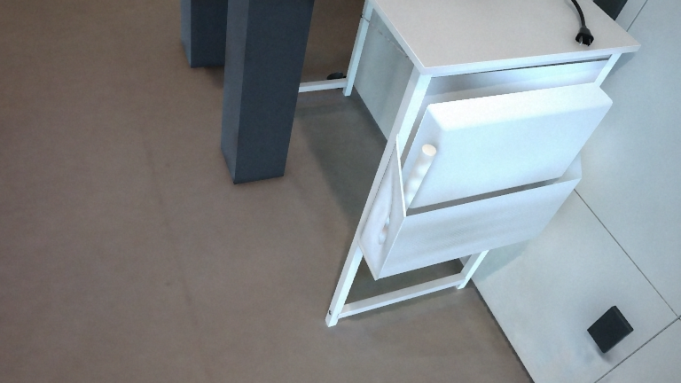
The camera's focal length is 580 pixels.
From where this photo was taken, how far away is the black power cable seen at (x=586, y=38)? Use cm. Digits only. 86.3
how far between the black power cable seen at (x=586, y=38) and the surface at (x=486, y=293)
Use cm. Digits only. 72.8
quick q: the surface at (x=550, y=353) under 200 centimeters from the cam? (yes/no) yes
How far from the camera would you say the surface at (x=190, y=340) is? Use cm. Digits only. 123.7
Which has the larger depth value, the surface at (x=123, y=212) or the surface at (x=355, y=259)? surface at (x=123, y=212)
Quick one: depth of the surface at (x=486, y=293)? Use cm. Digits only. 141.1
